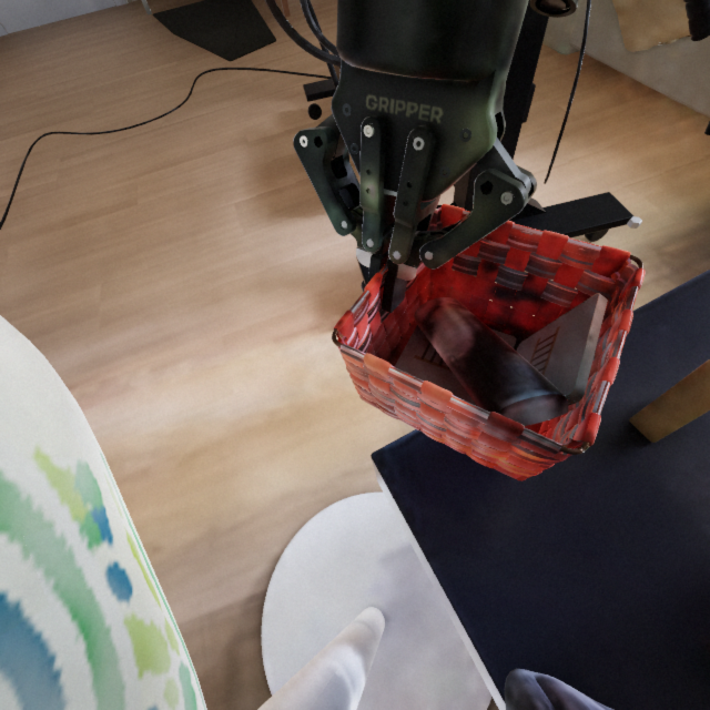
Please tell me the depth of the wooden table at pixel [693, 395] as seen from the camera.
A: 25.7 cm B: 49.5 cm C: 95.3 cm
A
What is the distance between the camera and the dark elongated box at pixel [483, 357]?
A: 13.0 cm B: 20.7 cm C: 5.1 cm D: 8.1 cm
B
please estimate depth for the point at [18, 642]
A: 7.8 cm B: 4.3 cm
A
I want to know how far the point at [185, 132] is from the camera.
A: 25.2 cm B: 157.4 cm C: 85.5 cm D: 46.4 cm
B
